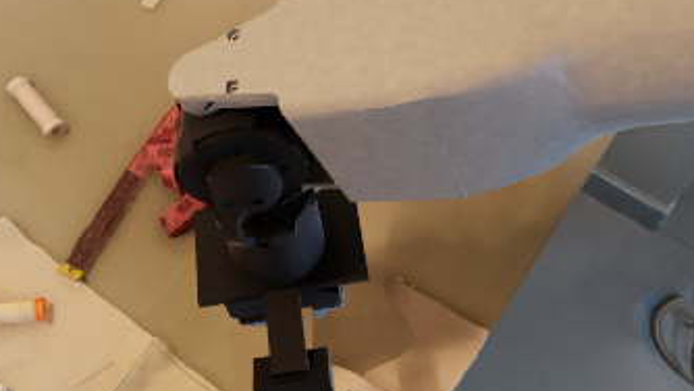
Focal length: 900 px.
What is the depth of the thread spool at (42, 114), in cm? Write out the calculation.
True size ≈ 6.1 cm
Endpoints: (12, 80), (59, 134)
Size in pixels = √((59 - 12)² + (134 - 80)²) = 72 px
Depth = focal length × true size / size in pixels = 900 × 6.1 / 72 = 76.2 cm
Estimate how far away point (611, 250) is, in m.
1.56
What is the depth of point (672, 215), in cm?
158.3
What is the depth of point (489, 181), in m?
0.41
